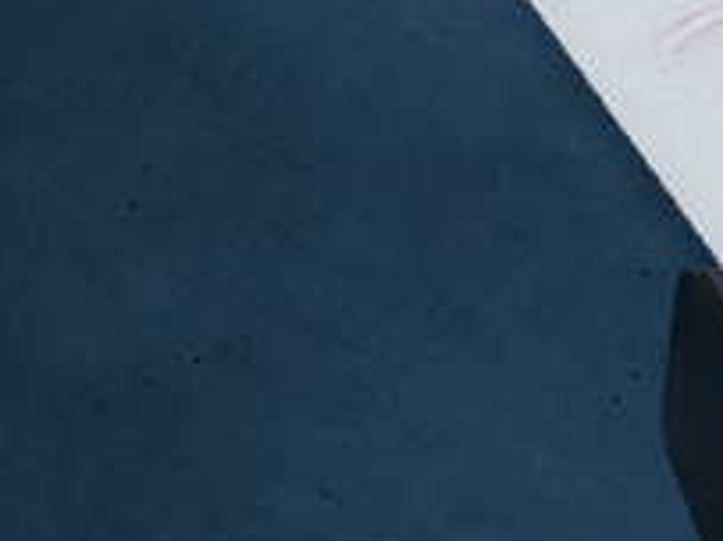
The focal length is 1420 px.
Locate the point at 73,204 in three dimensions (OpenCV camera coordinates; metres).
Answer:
(-0.052, -0.012, 0.251)

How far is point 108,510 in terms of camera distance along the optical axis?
0.921ft

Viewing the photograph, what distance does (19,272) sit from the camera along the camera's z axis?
0.841 feet

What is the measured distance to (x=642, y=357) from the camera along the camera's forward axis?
272 millimetres

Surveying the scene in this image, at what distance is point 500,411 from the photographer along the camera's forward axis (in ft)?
0.90

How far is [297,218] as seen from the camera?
0.26 meters

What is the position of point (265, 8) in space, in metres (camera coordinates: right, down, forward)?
(-0.016, -0.044, 0.237)

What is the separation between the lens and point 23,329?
26.2 cm

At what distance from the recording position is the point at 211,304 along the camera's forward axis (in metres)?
0.26

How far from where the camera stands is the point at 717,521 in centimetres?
13.4

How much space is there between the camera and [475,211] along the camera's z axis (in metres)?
0.26
